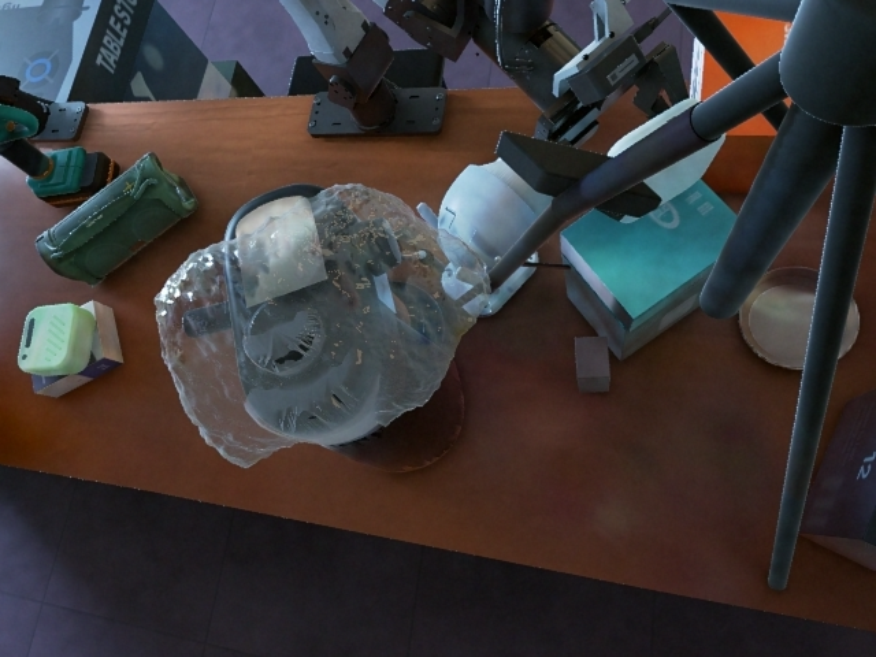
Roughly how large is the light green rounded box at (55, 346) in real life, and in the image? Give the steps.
True span ≈ 9.4 cm
Opposite edges: (51, 374), (62, 303)
Apparent span = sqrt((62 - 51)^2 + (374 - 303)^2) = 72 px
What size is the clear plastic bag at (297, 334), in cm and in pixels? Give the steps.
True span ≈ 26.9 cm
Opposite edges: (179, 396), (470, 246)
Apparent span = sqrt((470 - 179)^2 + (396 - 246)^2) = 327 px
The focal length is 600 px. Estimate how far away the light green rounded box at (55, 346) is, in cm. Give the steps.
Depth = focal length * true span / apparent span = 600 * 9.4 / 72 = 78.3 cm
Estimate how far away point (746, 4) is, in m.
0.276
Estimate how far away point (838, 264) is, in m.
0.275
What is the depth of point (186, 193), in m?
0.882
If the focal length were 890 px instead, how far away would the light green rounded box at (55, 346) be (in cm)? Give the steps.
Depth = focal length * true span / apparent span = 890 * 9.4 / 72 = 116.2 cm
